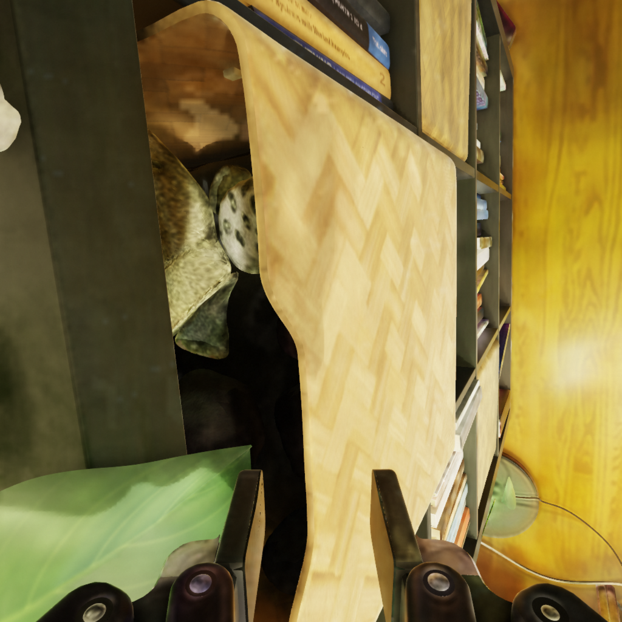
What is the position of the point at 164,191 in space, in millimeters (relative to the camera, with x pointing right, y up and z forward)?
(-86, 71, 248)

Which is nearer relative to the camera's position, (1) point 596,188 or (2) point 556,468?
(1) point 596,188

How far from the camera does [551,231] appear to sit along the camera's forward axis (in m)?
1.312

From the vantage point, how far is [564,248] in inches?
51.30

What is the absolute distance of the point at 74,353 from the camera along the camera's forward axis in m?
0.120

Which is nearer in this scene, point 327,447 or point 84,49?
point 84,49

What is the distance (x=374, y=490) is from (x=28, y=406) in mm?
112

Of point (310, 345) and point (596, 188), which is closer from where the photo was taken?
point (310, 345)

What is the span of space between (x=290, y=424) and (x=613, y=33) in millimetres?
1489

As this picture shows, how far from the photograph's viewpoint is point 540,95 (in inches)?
49.83

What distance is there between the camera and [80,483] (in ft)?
0.347

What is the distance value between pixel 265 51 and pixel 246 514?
13.9cm

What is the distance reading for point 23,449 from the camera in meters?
0.142

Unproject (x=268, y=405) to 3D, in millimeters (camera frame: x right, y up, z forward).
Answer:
(-32, -71, 318)

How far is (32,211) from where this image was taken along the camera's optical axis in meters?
0.116

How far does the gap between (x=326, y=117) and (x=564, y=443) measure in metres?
1.570

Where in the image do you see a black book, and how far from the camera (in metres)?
(343, 11), 0.322 metres

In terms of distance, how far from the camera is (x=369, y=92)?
370 millimetres
